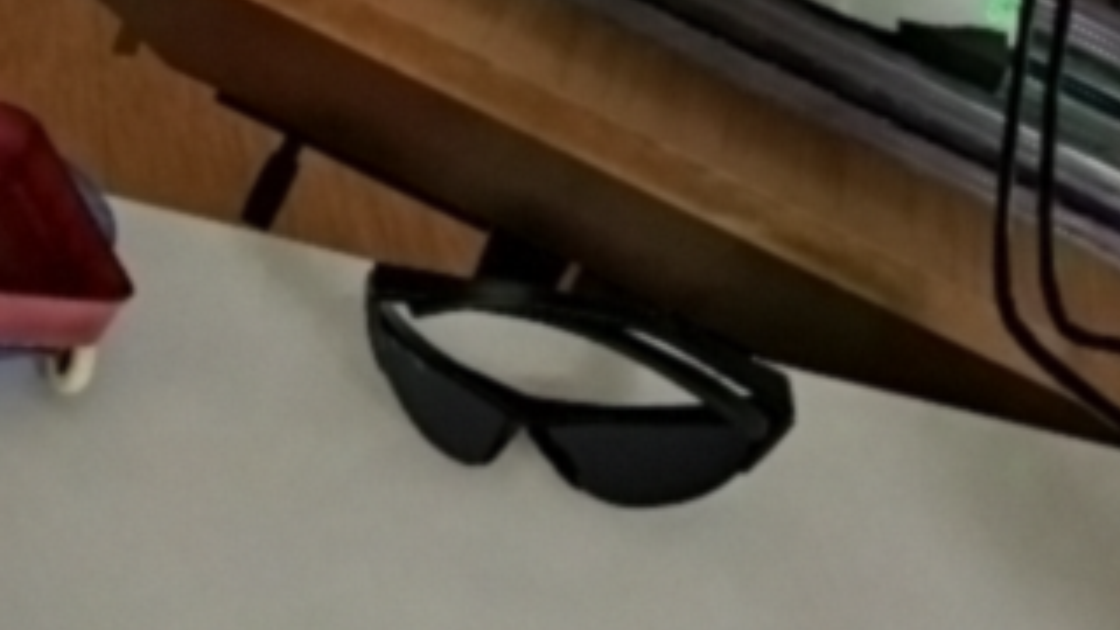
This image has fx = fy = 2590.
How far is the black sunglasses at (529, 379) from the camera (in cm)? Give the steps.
True size ≈ 13.0 cm
Edges: (368, 336), (776, 447)
Size in pixels = sqrt((776 - 368)^2 + (447 - 336)^2) = 423 px
Depth = focal length * true size / size in pixels = 2590 * 13.0 / 423 = 79.6 cm
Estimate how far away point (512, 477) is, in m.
0.766
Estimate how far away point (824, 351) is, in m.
1.030
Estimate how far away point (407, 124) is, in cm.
101.6
